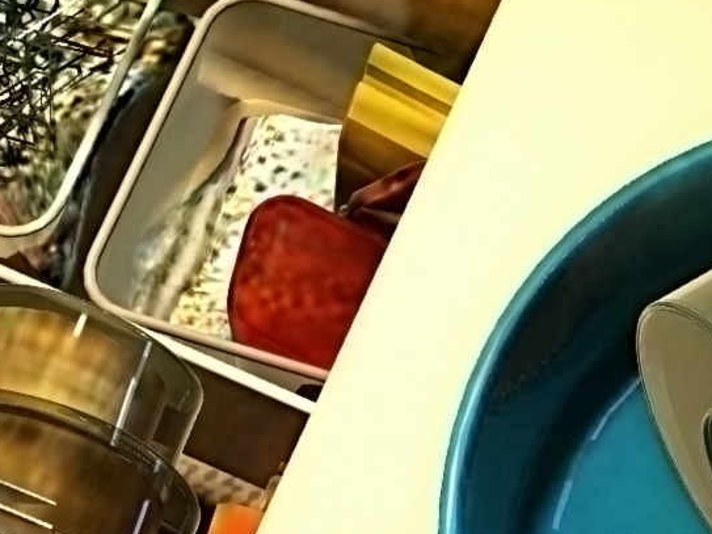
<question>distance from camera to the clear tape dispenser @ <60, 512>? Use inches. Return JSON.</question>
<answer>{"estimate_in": 23.5}</answer>
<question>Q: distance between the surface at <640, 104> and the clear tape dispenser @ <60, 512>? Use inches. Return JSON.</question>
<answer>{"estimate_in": 6.2}</answer>
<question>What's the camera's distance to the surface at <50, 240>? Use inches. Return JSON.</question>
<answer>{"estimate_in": 25.5}</answer>
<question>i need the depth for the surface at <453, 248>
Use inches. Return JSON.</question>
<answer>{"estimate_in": 18.9}</answer>
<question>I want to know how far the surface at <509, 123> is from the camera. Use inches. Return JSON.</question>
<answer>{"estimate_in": 19.1}</answer>
